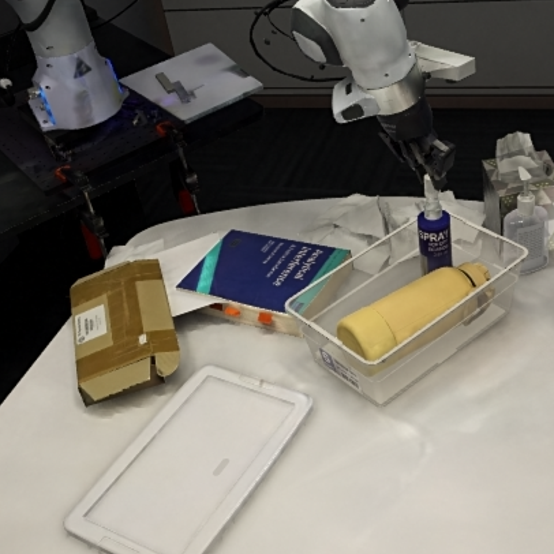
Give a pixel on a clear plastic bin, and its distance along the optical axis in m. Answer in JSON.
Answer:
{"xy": [442, 334], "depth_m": 1.259}

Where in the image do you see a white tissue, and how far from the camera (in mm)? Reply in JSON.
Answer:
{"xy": [506, 157], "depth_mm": 1450}

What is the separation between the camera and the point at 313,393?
1308mm

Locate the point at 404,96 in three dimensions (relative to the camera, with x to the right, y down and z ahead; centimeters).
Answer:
(16.8, -23.8, 116.0)

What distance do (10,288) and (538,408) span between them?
1.976 metres

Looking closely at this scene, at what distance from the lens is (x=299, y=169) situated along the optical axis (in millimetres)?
3224

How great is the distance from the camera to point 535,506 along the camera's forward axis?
1.090 meters

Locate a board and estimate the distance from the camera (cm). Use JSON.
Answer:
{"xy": [205, 78], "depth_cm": 187.9}

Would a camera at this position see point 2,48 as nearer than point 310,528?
No

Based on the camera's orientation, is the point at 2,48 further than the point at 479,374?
Yes

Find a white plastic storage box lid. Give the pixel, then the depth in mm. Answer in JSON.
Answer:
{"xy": [169, 485], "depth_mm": 1207}

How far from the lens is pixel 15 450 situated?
4.321ft

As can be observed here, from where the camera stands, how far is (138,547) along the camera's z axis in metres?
1.128

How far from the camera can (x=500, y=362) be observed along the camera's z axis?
4.246 ft

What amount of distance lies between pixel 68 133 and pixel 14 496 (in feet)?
2.388

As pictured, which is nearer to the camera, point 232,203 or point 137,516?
point 137,516

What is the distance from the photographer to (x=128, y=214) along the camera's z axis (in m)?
1.824

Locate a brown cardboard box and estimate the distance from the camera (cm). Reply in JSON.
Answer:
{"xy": [127, 310], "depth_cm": 143.8}

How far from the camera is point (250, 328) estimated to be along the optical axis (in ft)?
4.752

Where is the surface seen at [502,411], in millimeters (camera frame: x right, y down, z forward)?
(313, 186, 1219)

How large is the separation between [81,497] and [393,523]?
16.90 inches

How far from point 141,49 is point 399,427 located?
123.4cm
